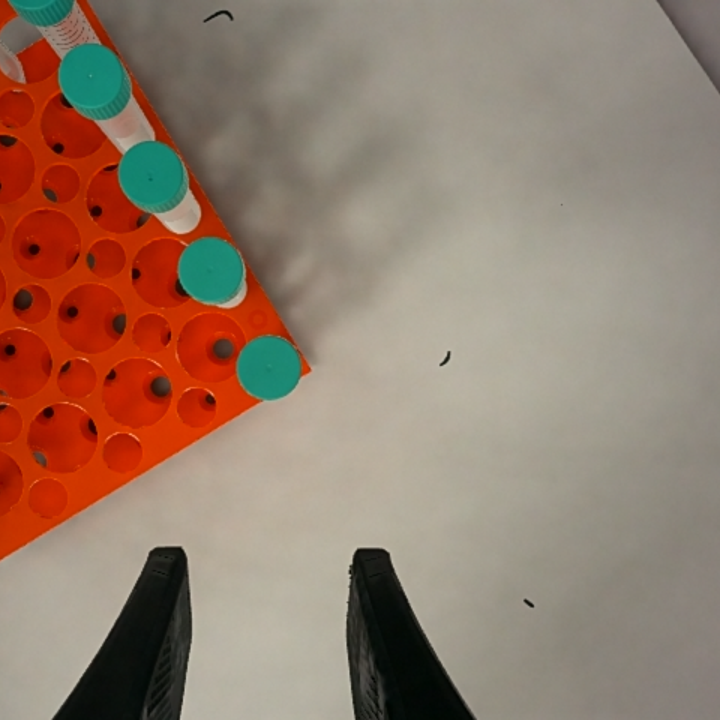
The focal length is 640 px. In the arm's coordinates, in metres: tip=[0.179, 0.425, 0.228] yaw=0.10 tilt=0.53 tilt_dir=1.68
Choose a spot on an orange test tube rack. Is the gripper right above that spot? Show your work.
Orange test tube rack: pixel (147, 438)
Spot straight below the gripper: (279, 438)
Gap right in the image ≈ -0.055 m
Gap up in the image ≈ 0.007 m
Image right, in the arm's axes = (cos(yaw), sin(yaw)) = (cos(0.10), sin(0.10)) = (0.995, 0.100)
Image up, in the arm's axes = (-sin(yaw), cos(yaw)) = (-0.100, 0.995)
Move = gap right · image right + gap up · image up = -0.055 · (0.995, 0.100) + 0.007 · (-0.100, 0.995) = (-0.055, 0.001) m
Goal = tip + move = (0.179, 0.425) + (-0.055, 0.001) = (0.124, 0.426) m
Distance to move = √((-0.055)² + 0.001²) = 0.055 m
Lined up (within 0.02 m)? 0.055 ≥ 0.02, so no
